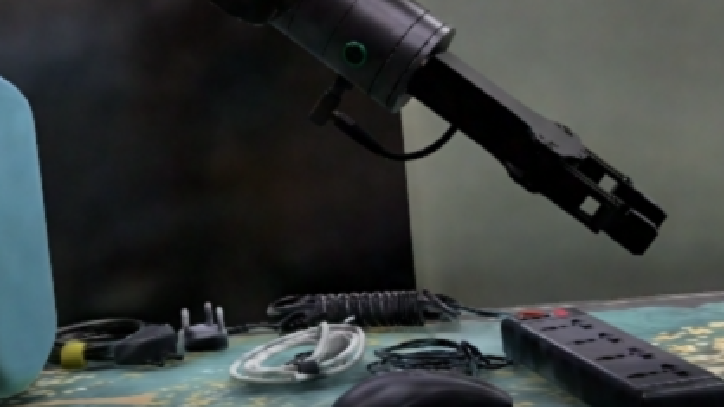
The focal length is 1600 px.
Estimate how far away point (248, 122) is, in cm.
120.6
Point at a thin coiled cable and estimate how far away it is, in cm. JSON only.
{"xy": [452, 359], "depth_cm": 99.7}
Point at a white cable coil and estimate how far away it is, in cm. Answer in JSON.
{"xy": [302, 366], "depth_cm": 101.3}
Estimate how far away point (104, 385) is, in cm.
108.3
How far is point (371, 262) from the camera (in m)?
1.20
